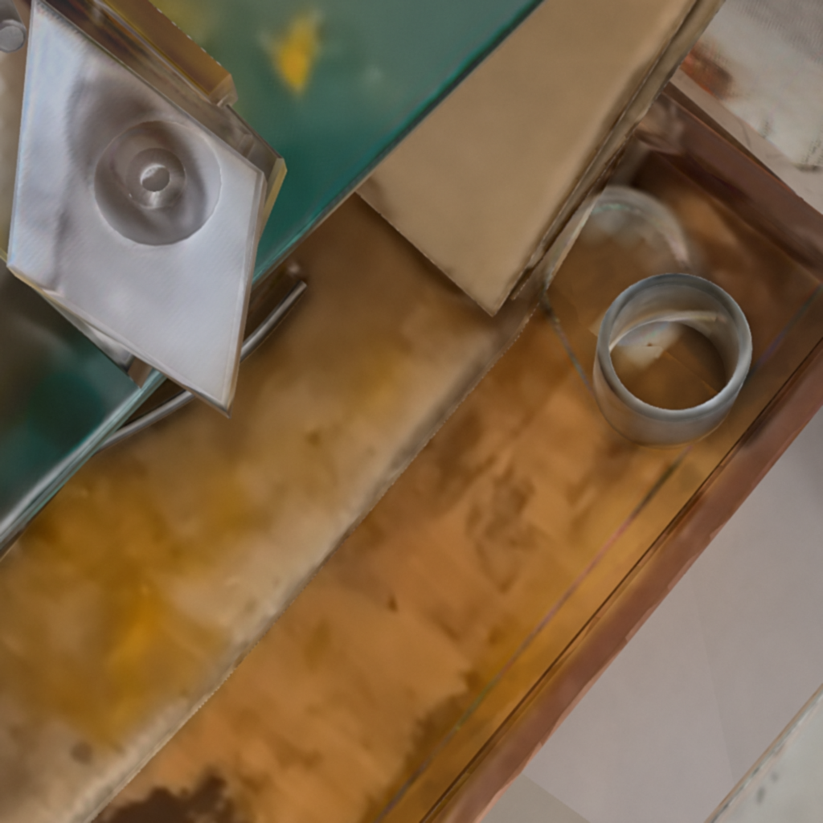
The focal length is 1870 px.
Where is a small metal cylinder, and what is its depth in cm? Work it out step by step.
Location: (678, 296)
Endpoints: (632, 442), (704, 279)
Size in pixels = sqrt((704 - 632)^2 + (442 - 279)^2) = 178 px
Physical size: about 8.1 cm
Distance from the camera = focal length * physical size / size in pixels = 1870 * 8.1 / 178 = 85.1 cm
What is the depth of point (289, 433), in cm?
83.4
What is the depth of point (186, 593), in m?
0.821
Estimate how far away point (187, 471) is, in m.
0.832
